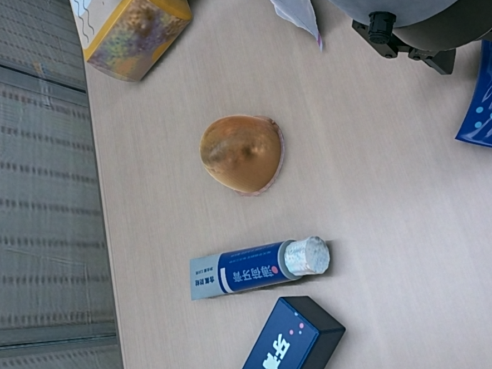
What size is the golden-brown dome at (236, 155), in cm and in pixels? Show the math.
True size: about 7.9 cm
Endpoints: (200, 155), (284, 155)
Size in the image = 284 - 200 = 84 px
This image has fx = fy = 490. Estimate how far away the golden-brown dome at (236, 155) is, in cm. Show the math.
Depth = focal length * true size / size in the image = 490 * 7.9 / 84 = 46.1 cm
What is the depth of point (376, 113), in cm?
42.1
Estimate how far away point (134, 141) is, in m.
0.63
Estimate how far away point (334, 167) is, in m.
0.44
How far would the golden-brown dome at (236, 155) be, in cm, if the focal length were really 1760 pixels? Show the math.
Depth = focal length * true size / size in the image = 1760 * 7.9 / 84 = 165.5 cm
